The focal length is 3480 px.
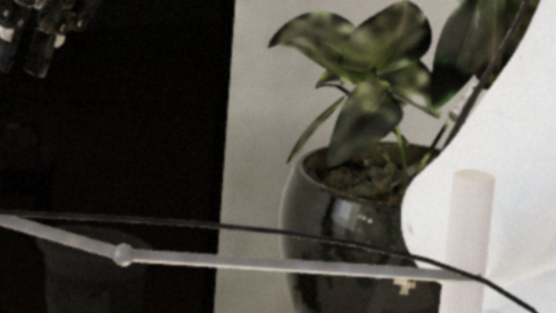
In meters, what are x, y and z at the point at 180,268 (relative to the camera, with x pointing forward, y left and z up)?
(3.456, 0.097, -0.111)

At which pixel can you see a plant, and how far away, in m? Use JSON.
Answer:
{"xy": [377, 173], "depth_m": 3.613}

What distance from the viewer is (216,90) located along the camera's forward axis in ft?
11.223

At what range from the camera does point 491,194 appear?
226.7 centimetres

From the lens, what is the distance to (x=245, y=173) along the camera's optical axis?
3.787 m

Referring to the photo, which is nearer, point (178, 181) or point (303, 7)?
point (178, 181)

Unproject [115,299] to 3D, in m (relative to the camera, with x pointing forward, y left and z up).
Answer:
(3.425, 0.160, -0.140)

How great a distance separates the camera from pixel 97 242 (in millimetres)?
2185

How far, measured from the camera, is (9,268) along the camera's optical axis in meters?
3.351

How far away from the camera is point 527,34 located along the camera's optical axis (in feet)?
8.481

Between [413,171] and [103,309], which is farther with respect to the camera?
[413,171]

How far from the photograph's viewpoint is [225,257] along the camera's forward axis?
2.212 meters

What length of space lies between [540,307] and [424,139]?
125.2 cm

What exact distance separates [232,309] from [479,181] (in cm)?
159.1

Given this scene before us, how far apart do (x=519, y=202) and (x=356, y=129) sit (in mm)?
961

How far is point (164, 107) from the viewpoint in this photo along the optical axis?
339.4 centimetres

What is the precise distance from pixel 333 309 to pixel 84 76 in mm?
393

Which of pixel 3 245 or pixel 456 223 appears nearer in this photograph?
pixel 456 223
